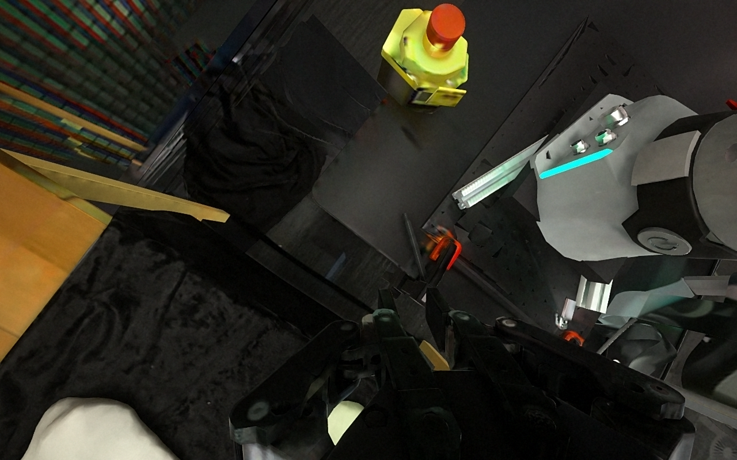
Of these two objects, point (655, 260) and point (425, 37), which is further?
point (655, 260)

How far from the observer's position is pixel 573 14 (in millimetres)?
434

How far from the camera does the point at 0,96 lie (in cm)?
56.1

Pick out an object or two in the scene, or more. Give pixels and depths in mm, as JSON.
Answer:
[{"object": "yellow emergency stop button", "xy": [420, 46], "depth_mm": 305}, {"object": "pen", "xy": [417, 251], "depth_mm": 361}]

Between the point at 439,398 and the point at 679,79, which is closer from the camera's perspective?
the point at 439,398

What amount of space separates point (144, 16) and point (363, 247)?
101.0 cm

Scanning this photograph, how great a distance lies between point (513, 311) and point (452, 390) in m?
0.364

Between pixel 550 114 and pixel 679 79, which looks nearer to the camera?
pixel 550 114

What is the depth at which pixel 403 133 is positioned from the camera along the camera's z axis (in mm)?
380

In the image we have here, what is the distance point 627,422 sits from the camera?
77 millimetres

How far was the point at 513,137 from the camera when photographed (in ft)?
1.283

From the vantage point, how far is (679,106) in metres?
0.273

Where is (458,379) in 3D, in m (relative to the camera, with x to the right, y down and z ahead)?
(0.030, 0.050, 0.088)

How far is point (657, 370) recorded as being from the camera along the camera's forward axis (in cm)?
42.0

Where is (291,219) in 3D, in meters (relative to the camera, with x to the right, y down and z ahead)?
(-0.343, -0.045, 1.181)

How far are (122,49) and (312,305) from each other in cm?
89.0

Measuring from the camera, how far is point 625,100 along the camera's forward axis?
0.348 metres

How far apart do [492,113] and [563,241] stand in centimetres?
21.3
